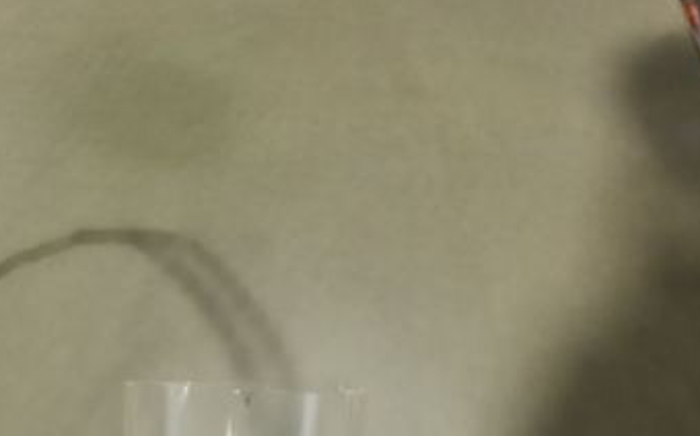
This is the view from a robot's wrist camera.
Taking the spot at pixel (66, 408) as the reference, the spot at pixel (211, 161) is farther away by 72mm.
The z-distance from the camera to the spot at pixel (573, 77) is 318mm.
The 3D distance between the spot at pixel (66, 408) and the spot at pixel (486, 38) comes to 338mm.
